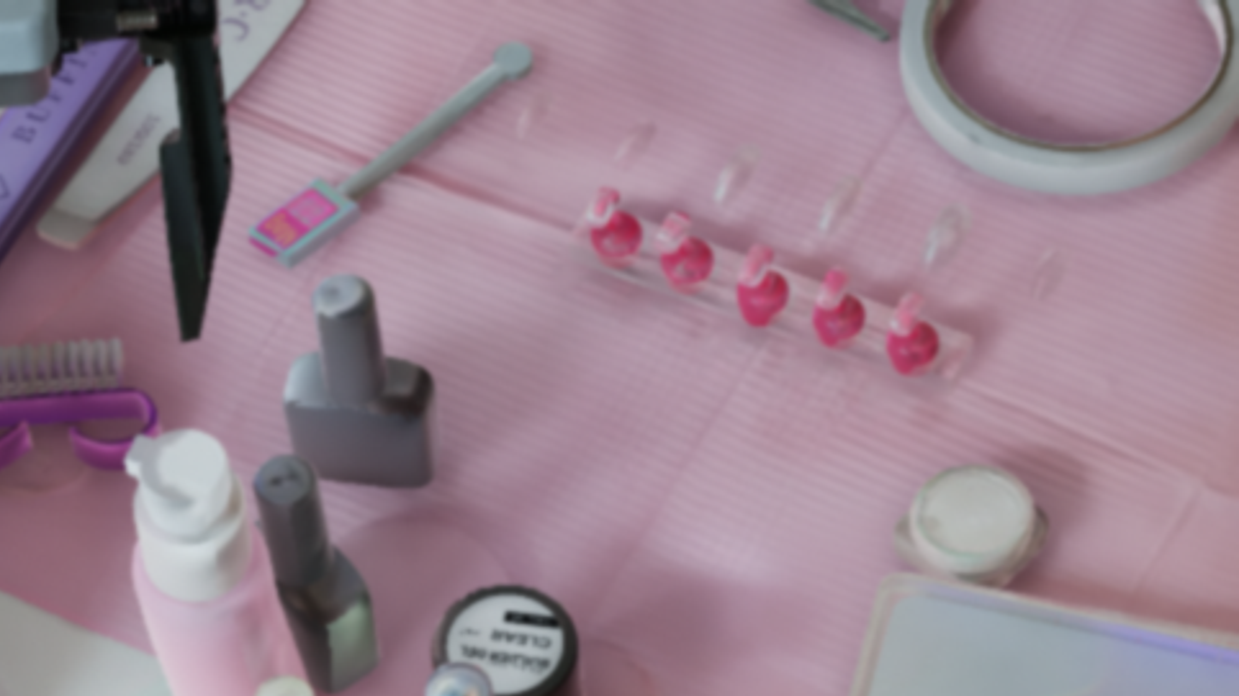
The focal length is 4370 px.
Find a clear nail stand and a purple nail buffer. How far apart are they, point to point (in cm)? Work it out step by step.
Clear nail stand: pixel (610, 245), depth ≈ 116.5 cm
Purple nail buffer: pixel (3, 191), depth ≈ 119.2 cm
Difference in the image plane ≈ 16.5 cm
Depth difference = 119.2 − 116.5 = 2.7 cm
Distance = √(difference in the image plane² + depth difference²) = √(16.5² + 2.7²) = 16.7 cm
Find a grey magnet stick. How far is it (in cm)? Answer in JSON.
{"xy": [314, 209], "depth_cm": 118.6}
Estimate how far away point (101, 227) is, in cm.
119.4
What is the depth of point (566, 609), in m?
1.077
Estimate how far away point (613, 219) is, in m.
1.159
